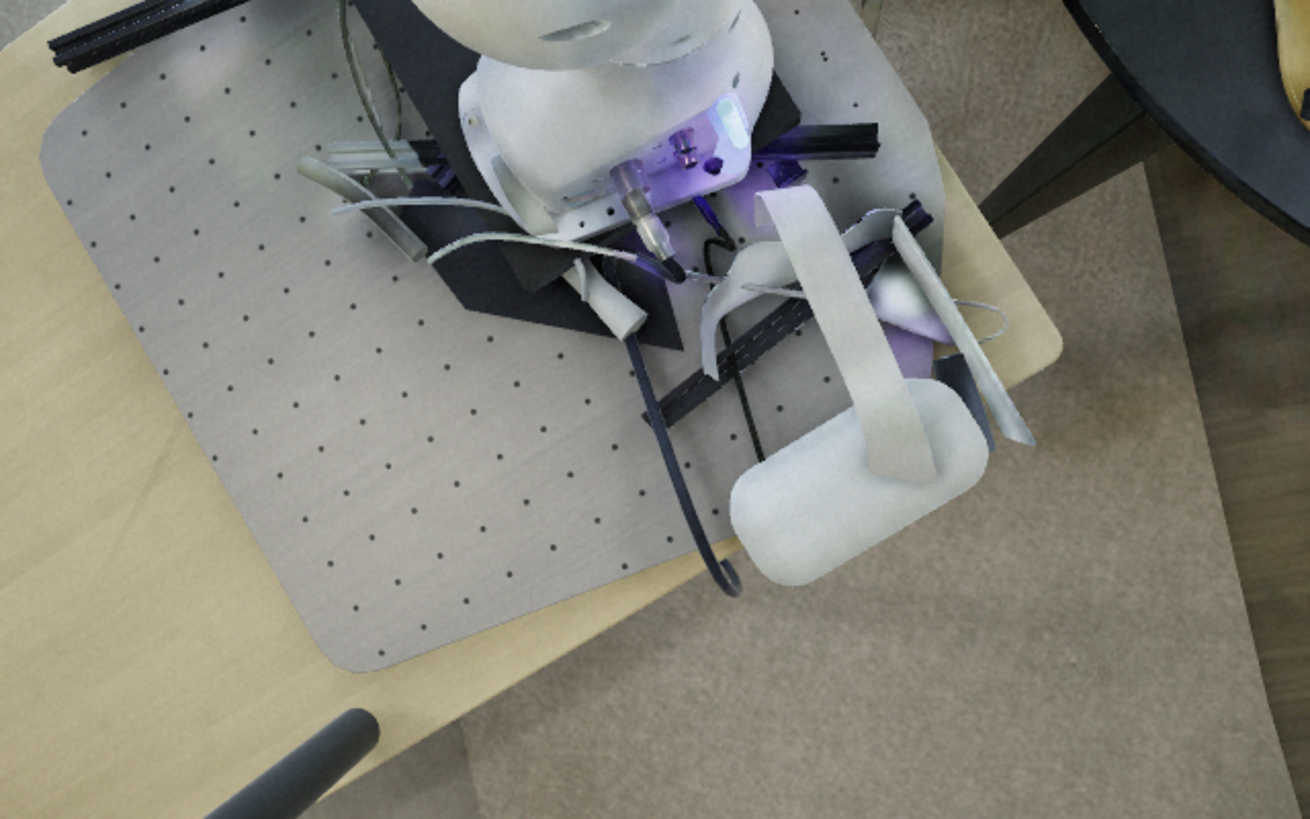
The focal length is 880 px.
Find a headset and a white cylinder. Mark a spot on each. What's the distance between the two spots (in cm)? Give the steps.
Headset: pixel (891, 478), depth ~ 54.5 cm
White cylinder: pixel (619, 306), depth ~ 63.4 cm
Offset across the image ~ 20.9 cm
Depth offset = 63.4 - 54.5 = 8.9 cm
Distance = sqrt(offset across the image**2 + depth offset**2) = sqrt(20.9**2 + 8.9**2) = 22.7 cm
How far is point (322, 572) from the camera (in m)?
0.69
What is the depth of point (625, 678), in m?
1.40
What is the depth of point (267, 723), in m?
0.71
